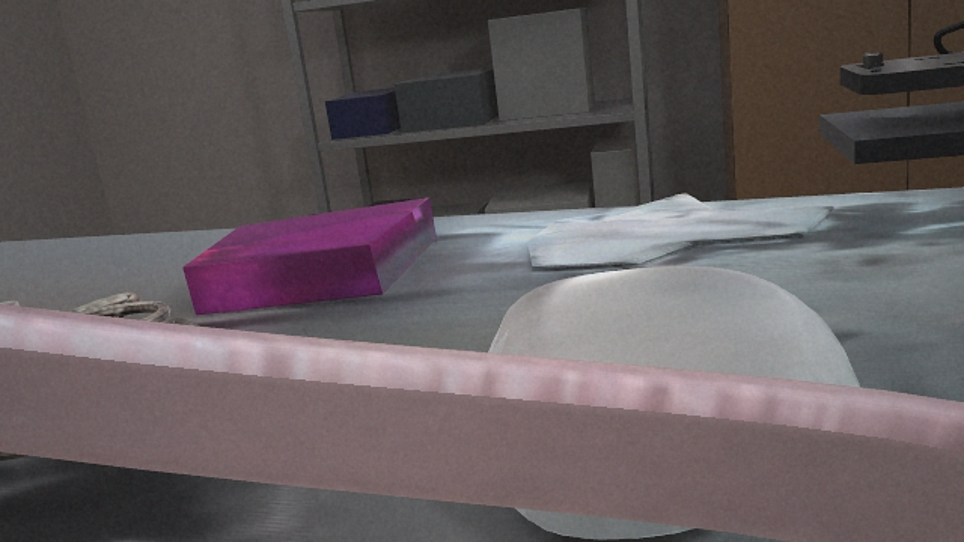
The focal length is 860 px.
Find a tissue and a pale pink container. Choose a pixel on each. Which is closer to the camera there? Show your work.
Tissue: at (660, 234), depth ≈ 35.3 cm
Pale pink container: at (308, 405), depth ≈ 8.0 cm
Compare the depths: 8.0 < 35.3
Closer to the camera: pale pink container
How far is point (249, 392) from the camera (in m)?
0.08
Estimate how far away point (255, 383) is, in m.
0.08
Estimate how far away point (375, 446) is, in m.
0.08
